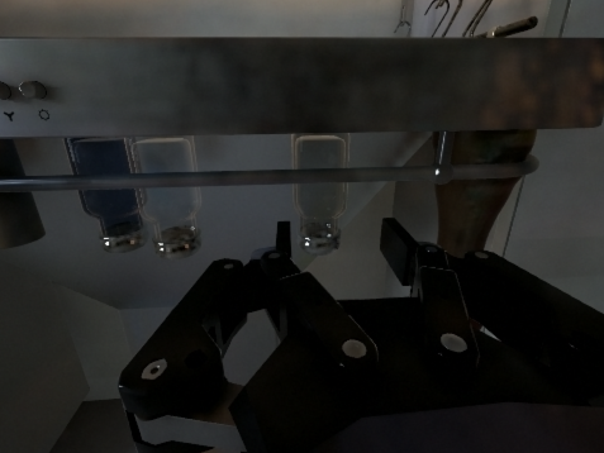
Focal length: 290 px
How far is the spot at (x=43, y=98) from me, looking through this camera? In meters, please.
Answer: 0.144 metres.
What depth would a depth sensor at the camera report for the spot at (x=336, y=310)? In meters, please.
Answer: 0.085 metres.
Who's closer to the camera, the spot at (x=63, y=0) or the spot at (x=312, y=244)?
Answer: The spot at (x=312, y=244).
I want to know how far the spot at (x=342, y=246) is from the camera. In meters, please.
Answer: 0.754 metres.
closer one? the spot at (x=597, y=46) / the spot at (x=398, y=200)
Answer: The spot at (x=597, y=46).
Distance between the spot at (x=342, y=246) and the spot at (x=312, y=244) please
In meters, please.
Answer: 0.540 metres.
